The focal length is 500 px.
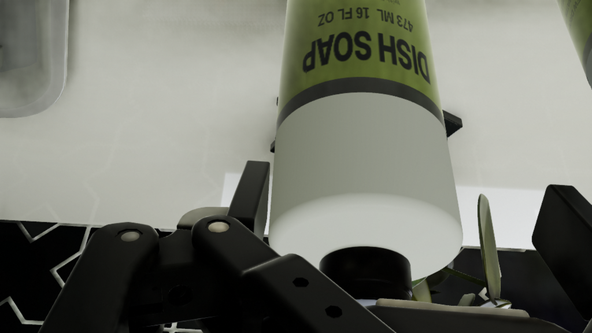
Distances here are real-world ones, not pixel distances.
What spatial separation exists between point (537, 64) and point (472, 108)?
0.174ft

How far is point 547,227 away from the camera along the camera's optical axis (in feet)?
0.492

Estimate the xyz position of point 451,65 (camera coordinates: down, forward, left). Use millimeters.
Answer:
(-66, 326, -101)

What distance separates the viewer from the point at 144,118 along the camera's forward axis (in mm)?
384

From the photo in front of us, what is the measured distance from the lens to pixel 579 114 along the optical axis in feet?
1.178

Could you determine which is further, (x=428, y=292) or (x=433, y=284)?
(x=433, y=284)

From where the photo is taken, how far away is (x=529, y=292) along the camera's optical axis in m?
0.506

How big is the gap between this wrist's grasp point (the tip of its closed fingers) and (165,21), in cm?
20.2

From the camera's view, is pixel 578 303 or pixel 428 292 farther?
pixel 428 292

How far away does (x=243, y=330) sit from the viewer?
0.100 m

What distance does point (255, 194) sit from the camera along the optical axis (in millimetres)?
133

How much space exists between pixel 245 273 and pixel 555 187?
0.103 meters

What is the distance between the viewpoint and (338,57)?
16.7 centimetres

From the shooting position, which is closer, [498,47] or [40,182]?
[498,47]

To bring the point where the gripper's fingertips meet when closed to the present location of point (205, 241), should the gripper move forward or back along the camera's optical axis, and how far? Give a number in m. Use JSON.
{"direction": "back", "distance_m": 0.062}

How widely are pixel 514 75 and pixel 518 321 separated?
27.3 cm

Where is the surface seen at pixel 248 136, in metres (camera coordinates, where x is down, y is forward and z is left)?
(-0.024, 0.397, 0.037)

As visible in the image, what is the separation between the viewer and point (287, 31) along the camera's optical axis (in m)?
0.202

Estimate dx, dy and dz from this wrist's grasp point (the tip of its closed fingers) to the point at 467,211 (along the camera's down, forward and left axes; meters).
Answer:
(0.038, 0.307, -0.128)

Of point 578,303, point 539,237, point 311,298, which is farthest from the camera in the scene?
point 539,237

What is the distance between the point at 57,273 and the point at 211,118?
254 millimetres

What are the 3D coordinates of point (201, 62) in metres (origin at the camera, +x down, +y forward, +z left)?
(-0.069, 0.333, 0.063)

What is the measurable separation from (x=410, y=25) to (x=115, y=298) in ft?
0.464

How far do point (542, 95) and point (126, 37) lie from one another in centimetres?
28.0

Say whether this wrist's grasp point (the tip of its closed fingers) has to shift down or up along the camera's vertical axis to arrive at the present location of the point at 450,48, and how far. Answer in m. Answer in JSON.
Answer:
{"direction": "up", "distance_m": 0.079}

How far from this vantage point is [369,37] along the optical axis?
0.562 ft

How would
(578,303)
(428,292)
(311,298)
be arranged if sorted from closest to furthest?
(311,298) < (578,303) < (428,292)
